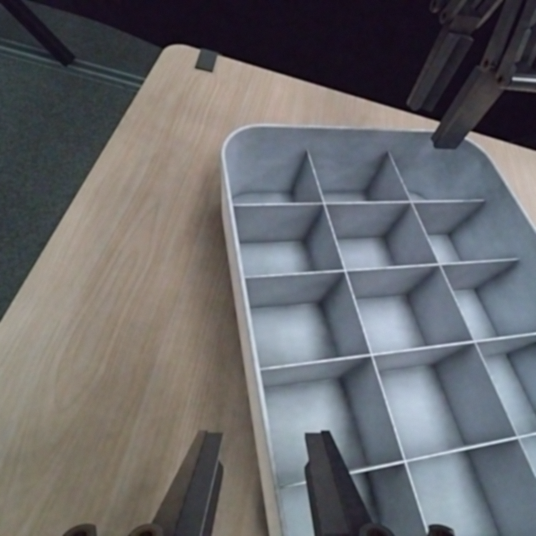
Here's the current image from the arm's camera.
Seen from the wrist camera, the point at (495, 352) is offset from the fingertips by nineteen centimetres right.
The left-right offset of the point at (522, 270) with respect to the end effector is twenty-one centimetres right.
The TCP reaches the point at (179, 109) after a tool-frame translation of nine centimetres left, twenty-four centimetres up and twenty-four centimetres forward.
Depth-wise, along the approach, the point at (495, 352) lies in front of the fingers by thirteen centimetres.
